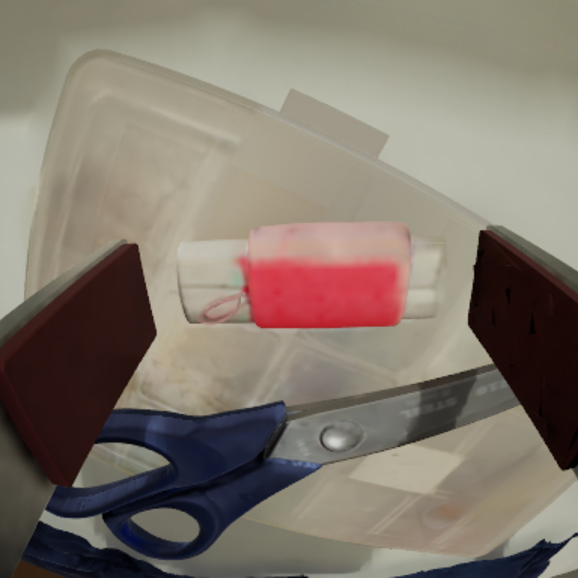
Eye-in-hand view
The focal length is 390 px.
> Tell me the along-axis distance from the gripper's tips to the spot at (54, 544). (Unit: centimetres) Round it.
Looking down the gripper's axis, the fingertips are behind the spot at (54, 544) by 2cm.
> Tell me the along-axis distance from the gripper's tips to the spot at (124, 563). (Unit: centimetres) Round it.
Looking down the gripper's axis, the fingertips are behind the spot at (124, 563) by 3cm.
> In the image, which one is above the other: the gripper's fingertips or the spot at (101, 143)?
The spot at (101, 143) appears above the gripper's fingertips in the image.
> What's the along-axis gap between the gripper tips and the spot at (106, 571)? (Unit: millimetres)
Counting only the direction the gripper points, the spot at (106, 571) is ahead of the jaw tips by 26mm.
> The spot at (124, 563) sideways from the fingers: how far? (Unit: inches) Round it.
I need to move sideways to line up with the spot at (124, 563), and the move is 5in left.
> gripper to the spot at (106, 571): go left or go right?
Relative to the gripper, the spot at (106, 571) is on the left.
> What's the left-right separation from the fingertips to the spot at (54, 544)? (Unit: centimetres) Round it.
To line the gripper up with the spot at (54, 544), it needs to move 17cm left.
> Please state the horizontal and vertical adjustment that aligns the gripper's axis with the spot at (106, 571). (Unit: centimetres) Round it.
The sideways and vertical offset from the gripper's axis to the spot at (106, 571) is 14cm left and 23cm down.
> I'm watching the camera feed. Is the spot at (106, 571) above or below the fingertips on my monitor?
The spot at (106, 571) appears below the fingertips in the picture.
